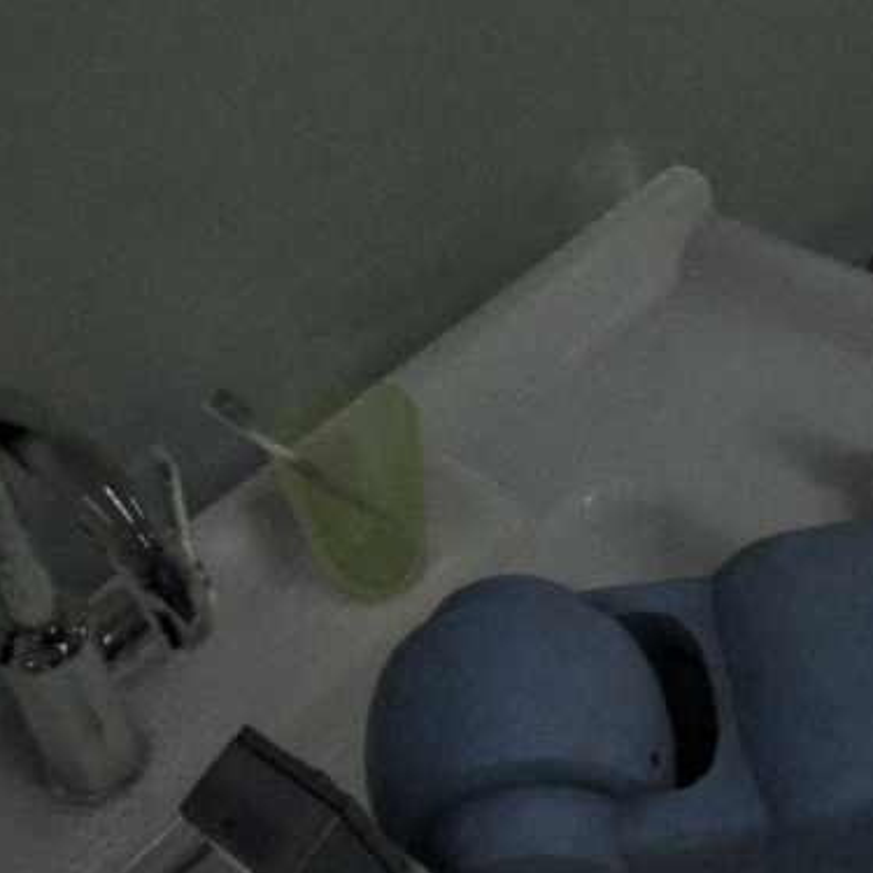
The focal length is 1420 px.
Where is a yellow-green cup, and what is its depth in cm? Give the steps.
Pixel: (368, 422)
Endpoints: (339, 379), (359, 602)
Size in the image = √((359 − 339)² + (602 − 379)²) = 224 px
Real size ≈ 11.5 cm
Distance from the camera = focal length × real size ÷ size in the image = 1420 × 11.5 ÷ 224 = 72.9 cm
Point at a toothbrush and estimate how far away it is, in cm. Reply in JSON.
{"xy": [224, 410], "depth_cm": 62.6}
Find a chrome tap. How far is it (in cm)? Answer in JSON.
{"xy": [91, 757], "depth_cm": 64.3}
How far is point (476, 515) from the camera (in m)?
0.781
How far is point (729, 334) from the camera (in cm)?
89.7
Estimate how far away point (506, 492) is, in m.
0.796
